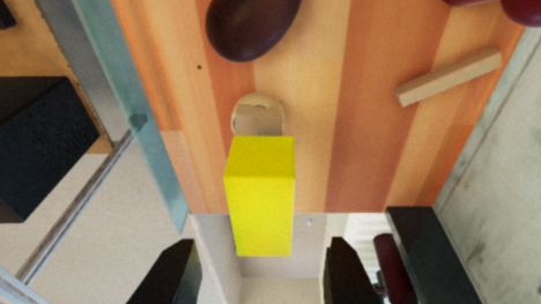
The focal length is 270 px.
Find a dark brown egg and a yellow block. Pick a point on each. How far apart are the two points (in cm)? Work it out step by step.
Dark brown egg: pixel (238, 14), depth ~ 12.6 cm
Yellow block: pixel (260, 168), depth ~ 11.0 cm
Offset in the image plane ~ 7.1 cm
Depth offset = 12.6 - 11.0 = 1.6 cm
Straight-line distance = sqrt(offset in the image plane**2 + depth offset**2) = sqrt(7.1**2 + 1.6**2) = 7.3 cm
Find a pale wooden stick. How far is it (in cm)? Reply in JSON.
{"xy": [432, 84], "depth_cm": 17.8}
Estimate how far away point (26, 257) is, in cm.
137.4
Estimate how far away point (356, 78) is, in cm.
18.7
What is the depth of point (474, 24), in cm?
16.6
